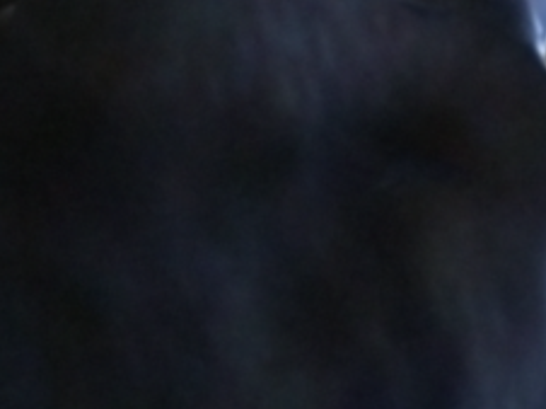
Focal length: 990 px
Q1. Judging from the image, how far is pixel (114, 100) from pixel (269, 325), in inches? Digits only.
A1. 1.7

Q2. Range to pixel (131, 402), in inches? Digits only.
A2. 5.9

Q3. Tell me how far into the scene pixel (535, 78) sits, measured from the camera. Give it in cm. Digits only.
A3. 17.5

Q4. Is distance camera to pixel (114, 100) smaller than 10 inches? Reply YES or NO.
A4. YES

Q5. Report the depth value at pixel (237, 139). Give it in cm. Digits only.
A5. 15.5

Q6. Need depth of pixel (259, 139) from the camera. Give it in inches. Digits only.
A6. 6.1

